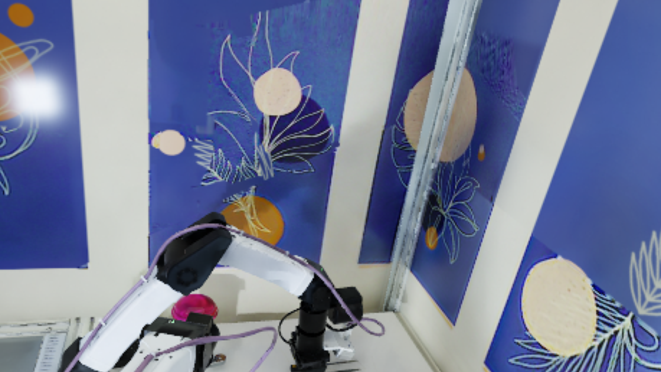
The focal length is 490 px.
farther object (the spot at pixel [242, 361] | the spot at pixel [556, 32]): the spot at pixel [242, 361]
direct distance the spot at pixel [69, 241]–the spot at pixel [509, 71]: 983mm
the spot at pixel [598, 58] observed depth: 777mm
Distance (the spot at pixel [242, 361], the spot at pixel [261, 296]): 212mm
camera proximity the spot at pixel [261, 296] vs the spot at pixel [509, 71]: the spot at pixel [509, 71]
